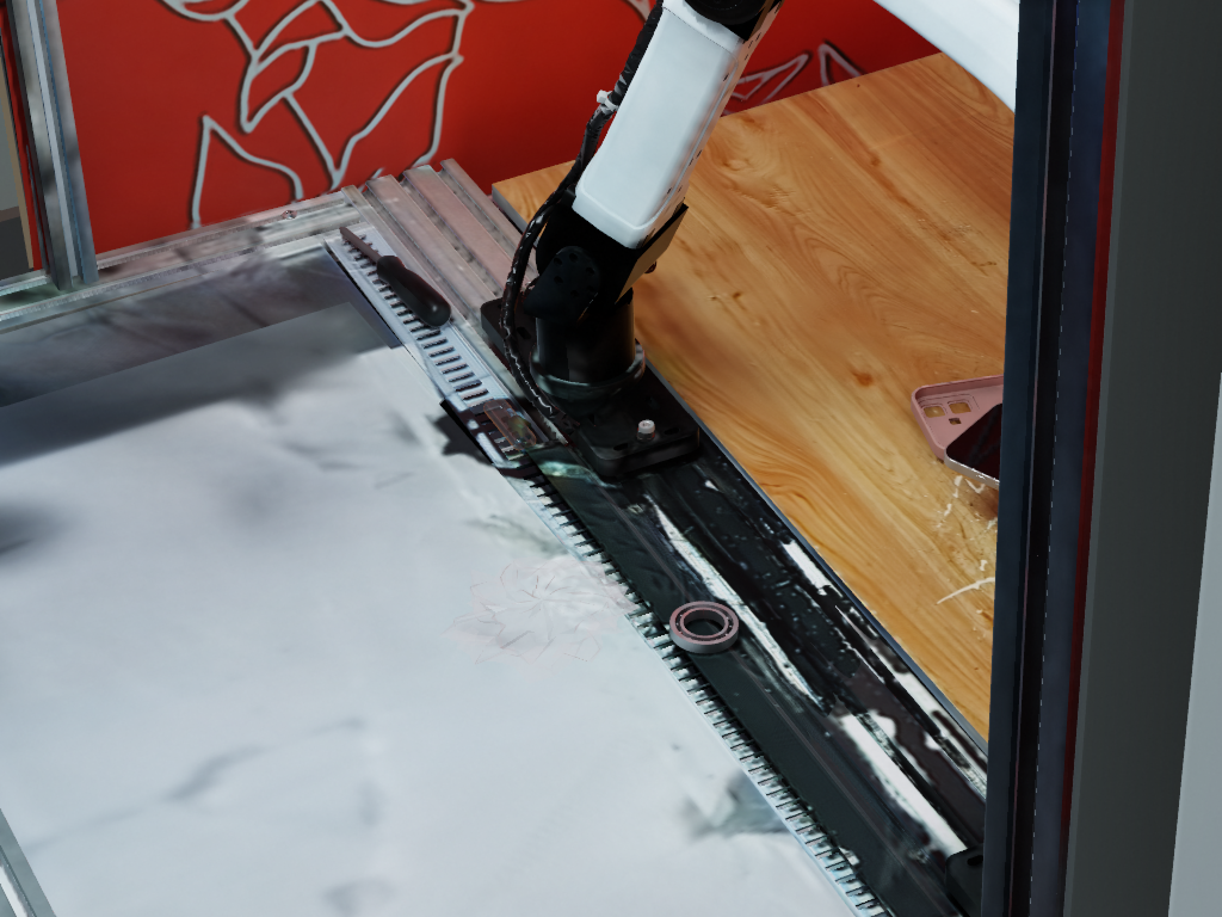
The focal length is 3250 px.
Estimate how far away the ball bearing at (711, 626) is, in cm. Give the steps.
Real size ~ 4.1 cm
Opposite edges: (669, 626), (738, 626)
Apparent size = 738 - 669 = 69 px
Depth = focal length * real size / apparent size = 3250 * 4.1 / 69 = 193.1 cm
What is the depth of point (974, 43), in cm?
180.7
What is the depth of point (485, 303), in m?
2.20
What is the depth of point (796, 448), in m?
2.09
